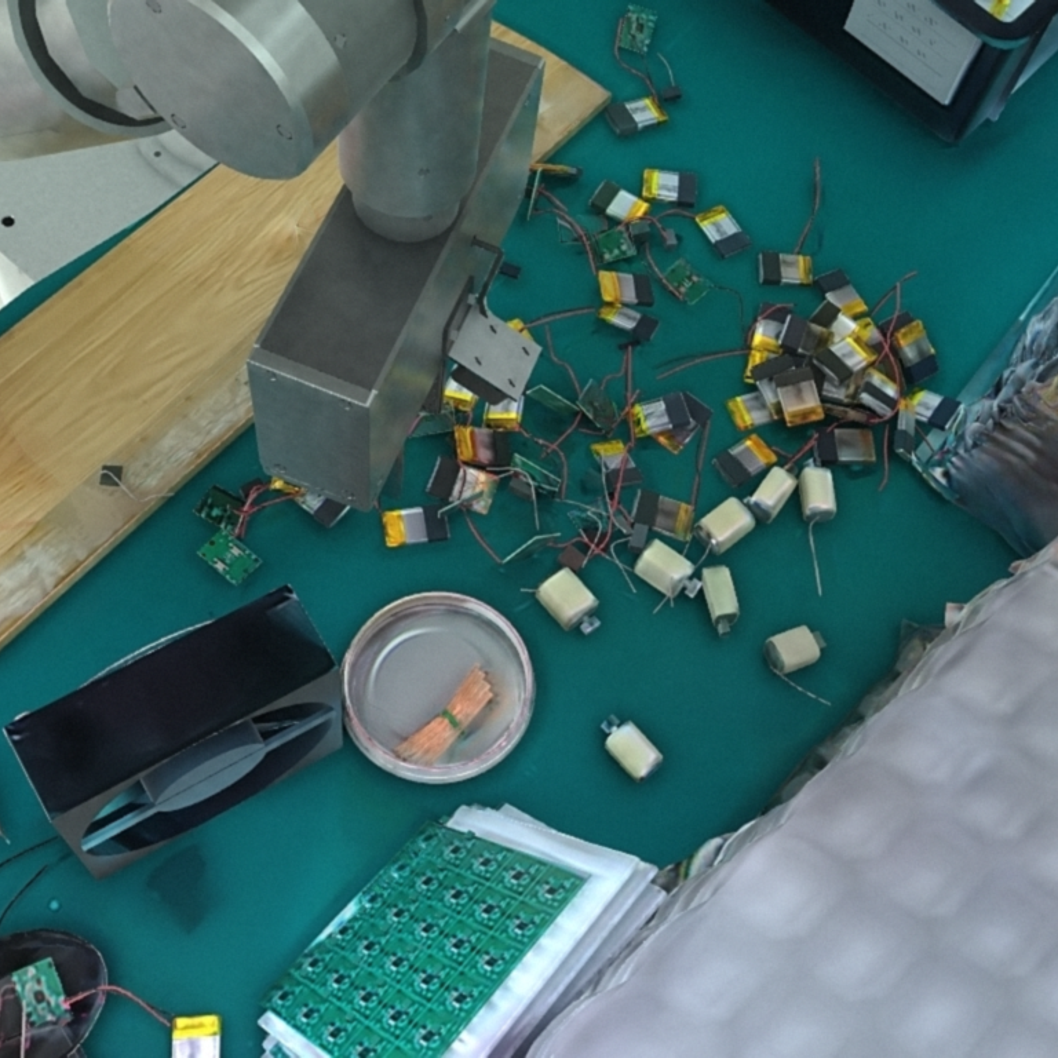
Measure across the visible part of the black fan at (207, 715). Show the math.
Real size ~ 11.8 cm
Edge pixels: (42, 807), (327, 649)
Size in pixels = sqrt((327 - 42)**2 + (807 - 649)**2) = 326 px
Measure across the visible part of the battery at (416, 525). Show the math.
Real size ~ 3.1 cm
Edge pixels: (384, 531), (447, 520)
Size in pixels = sqrt((447 - 384)**2 + (531 - 520)**2) = 64 px
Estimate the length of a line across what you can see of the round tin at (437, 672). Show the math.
Real size ~ 9.2 cm
Edge pixels: (437, 592), (437, 783)
Size in pixels = 783 - 592 = 191 px
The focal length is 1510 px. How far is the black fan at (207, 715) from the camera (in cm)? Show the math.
Distance from the camera = focal length * real size / size in pixels = 1510 * 11.8 / 326 = 54.7 cm
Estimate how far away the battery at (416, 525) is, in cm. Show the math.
Distance from the camera = focal length * real size / size in pixels = 1510 * 3.1 / 64 = 73.1 cm
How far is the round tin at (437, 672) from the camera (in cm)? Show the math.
Distance from the camera = focal length * real size / size in pixels = 1510 * 9.2 / 191 = 72.7 cm
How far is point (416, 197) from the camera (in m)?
0.494
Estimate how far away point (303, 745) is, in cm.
67.5
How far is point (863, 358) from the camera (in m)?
0.812
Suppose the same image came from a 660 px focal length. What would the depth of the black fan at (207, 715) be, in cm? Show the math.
Distance from the camera = focal length * real size / size in pixels = 660 * 11.8 / 326 = 23.9 cm
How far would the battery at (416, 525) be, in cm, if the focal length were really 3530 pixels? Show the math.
Distance from the camera = focal length * real size / size in pixels = 3530 * 3.1 / 64 = 171.0 cm
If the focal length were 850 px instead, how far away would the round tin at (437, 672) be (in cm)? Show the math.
Distance from the camera = focal length * real size / size in pixels = 850 * 9.2 / 191 = 40.9 cm
